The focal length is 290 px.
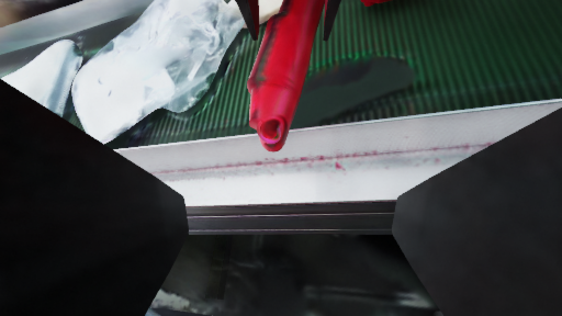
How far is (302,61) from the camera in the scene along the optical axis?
0.171 metres

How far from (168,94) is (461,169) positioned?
32.0 centimetres

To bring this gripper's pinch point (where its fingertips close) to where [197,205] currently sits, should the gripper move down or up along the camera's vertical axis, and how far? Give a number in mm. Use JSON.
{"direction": "down", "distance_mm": 25}

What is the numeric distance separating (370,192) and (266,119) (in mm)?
97

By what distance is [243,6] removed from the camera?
0.531ft

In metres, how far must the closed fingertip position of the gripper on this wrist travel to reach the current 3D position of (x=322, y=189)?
0.140

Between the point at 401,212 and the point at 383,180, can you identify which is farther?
the point at 383,180

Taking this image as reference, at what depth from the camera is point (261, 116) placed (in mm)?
157

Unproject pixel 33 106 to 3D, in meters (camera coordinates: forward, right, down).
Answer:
(0.032, -0.027, -0.006)

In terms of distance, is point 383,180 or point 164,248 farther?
point 383,180

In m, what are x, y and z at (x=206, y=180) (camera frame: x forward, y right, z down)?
(0.254, -0.065, 0.020)

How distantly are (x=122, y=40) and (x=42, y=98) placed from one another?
0.419ft

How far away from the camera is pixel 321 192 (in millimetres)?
215

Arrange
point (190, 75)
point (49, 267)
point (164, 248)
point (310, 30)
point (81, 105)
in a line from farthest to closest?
point (81, 105), point (190, 75), point (310, 30), point (164, 248), point (49, 267)

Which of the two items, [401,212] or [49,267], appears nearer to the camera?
[49,267]

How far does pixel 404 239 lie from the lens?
7.2 centimetres

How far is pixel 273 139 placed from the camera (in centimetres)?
15.4

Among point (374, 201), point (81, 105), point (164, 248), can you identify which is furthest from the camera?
point (81, 105)

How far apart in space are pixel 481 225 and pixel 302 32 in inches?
6.12

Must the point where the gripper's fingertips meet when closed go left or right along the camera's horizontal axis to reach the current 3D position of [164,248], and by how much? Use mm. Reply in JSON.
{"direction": "left", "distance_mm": 28}

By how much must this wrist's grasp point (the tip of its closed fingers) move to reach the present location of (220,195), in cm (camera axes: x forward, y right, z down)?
(16.3, -5.4, 1.7)

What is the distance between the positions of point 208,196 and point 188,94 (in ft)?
0.399

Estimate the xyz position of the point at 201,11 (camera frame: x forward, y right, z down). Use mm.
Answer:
(353, -97, -179)

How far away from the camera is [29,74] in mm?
416

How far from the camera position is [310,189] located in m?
0.219

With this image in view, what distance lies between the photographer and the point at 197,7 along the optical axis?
1.163ft
